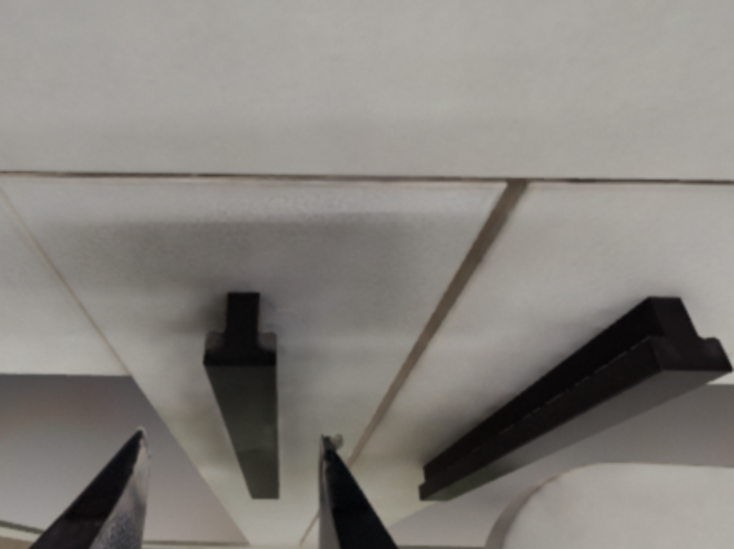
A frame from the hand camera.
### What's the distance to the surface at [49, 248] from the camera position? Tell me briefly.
The estimated depth of the surface at [49, 248] from the camera is 7 centimeters.

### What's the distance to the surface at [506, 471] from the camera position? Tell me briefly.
The estimated depth of the surface at [506, 471] from the camera is 16 centimeters.

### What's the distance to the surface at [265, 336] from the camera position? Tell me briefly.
The estimated depth of the surface at [265, 336] from the camera is 8 centimeters.

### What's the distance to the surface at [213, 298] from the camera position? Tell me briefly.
The estimated depth of the surface at [213, 298] from the camera is 8 centimeters.

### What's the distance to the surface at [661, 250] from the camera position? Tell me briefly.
The estimated depth of the surface at [661, 250] from the camera is 9 centimeters.

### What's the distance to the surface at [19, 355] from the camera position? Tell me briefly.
The estimated depth of the surface at [19, 355] from the camera is 10 centimeters.

